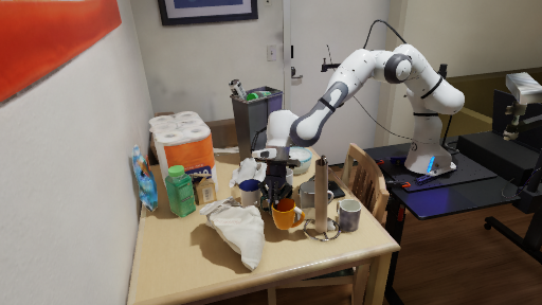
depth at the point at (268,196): 1.2 metres.
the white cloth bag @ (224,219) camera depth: 1.1 metres.
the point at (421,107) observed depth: 1.4 metres.
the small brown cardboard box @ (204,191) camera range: 1.3 metres.
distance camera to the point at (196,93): 2.4 metres.
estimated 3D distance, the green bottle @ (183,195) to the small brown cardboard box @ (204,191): 0.1 metres.
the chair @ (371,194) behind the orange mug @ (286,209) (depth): 0.2 metres.
